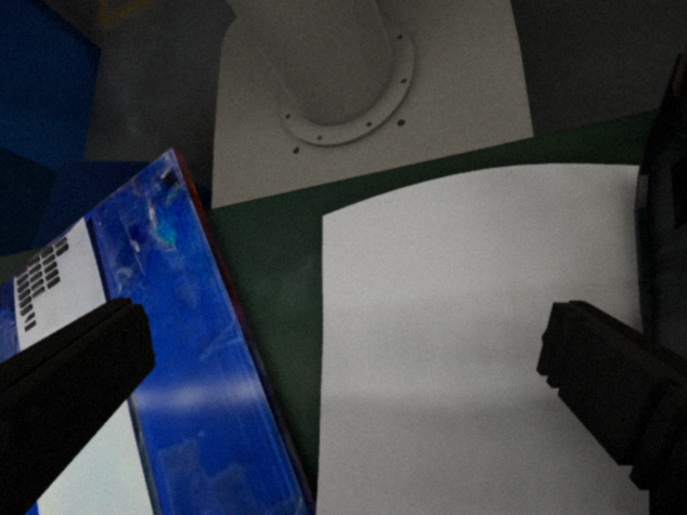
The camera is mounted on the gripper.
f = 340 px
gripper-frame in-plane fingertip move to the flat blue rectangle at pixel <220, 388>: Left 55 mm / down 59 mm.
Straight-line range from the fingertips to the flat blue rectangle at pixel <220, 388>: 99 mm.
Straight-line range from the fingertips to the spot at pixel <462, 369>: 59 mm.
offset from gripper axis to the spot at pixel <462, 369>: Right 37 mm / down 32 mm.
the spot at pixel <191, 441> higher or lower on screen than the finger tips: Lower.
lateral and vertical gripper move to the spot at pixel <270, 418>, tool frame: Left 32 mm / down 63 mm.
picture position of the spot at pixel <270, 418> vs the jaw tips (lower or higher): Lower.
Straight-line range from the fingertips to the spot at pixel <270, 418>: 84 mm.
